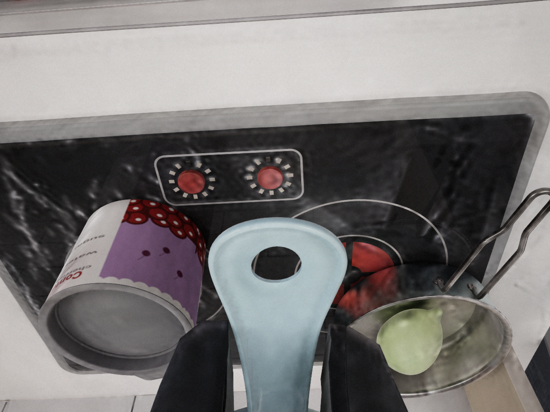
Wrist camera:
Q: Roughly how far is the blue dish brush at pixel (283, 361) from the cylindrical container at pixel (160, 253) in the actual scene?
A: The blue dish brush at pixel (283, 361) and the cylindrical container at pixel (160, 253) sit about 0.100 m from each other.
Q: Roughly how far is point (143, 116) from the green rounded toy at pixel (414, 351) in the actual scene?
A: Point (143, 116) and the green rounded toy at pixel (414, 351) sit about 0.185 m from each other.
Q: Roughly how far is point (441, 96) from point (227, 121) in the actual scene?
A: Point (441, 96) and point (227, 121) sit about 0.090 m from each other.
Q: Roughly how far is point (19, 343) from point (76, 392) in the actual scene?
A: Point (19, 343) and point (76, 392) sit about 0.066 m from each other.
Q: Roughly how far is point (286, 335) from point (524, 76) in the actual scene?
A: Point (286, 335) and point (524, 76) sit about 0.150 m from each other.
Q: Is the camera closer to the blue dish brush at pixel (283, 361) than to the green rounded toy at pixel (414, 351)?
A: yes
